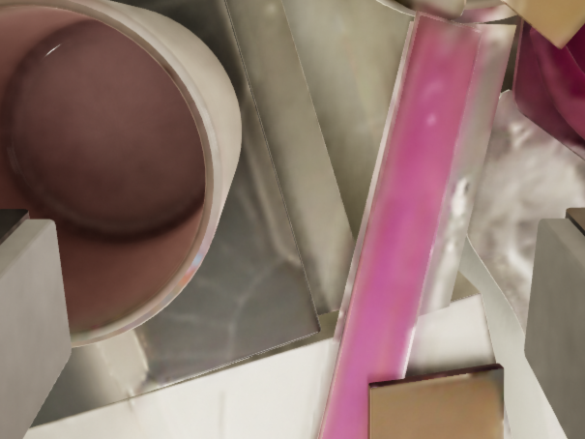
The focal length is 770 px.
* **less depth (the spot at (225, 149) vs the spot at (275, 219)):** spot at (225, 149)
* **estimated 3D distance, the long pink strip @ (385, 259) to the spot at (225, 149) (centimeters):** 10
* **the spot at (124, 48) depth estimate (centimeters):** 25
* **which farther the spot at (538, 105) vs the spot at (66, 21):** spot at (538, 105)
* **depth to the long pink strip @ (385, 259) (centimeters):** 27
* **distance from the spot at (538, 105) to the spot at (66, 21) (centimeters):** 17
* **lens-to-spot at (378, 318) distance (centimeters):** 27
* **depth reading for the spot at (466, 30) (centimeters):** 25
